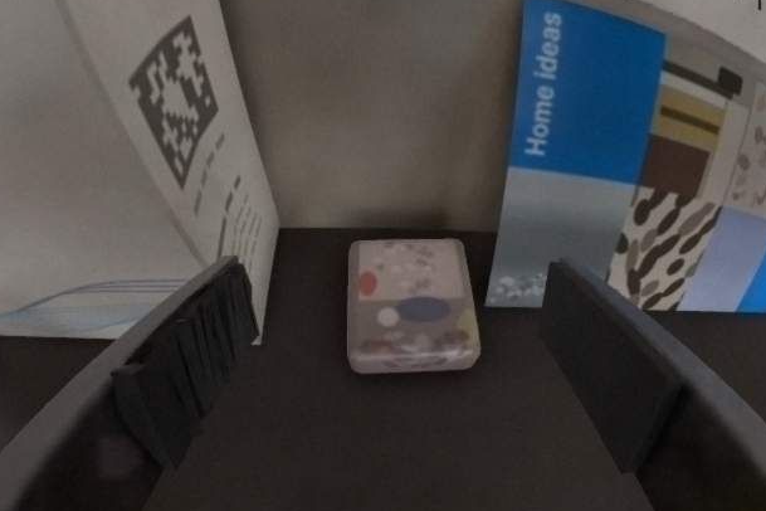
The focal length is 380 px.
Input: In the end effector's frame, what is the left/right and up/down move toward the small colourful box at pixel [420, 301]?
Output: 1.0 cm right and 3.0 cm down
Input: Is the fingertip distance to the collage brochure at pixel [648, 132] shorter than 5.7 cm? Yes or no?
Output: no
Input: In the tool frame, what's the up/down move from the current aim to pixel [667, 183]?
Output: 2.8 cm up
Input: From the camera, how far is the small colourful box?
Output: approx. 15.6 cm
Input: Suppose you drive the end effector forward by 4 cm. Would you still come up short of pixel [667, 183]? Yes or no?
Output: yes
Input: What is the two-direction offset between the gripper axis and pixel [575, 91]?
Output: 6.6 cm right and 5.8 cm up
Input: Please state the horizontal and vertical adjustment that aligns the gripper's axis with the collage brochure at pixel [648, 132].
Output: 10.3 cm right and 4.8 cm up
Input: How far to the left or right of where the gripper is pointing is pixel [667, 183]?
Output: 12.1 cm right
